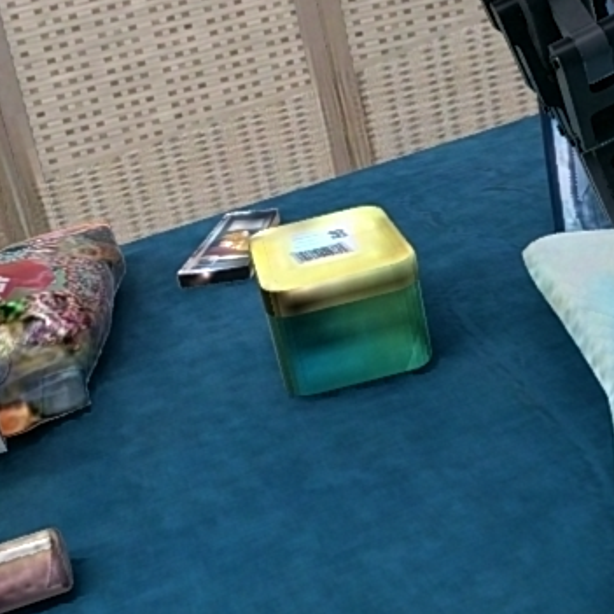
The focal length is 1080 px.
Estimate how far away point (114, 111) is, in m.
1.51
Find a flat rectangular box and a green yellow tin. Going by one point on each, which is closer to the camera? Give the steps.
Flat rectangular box: at (226, 252), depth ≈ 66.1 cm
Green yellow tin: at (307, 343), depth ≈ 48.9 cm
Depths: 48.9 < 66.1
Closer to the camera: green yellow tin
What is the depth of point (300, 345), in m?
0.49
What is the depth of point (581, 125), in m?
0.38
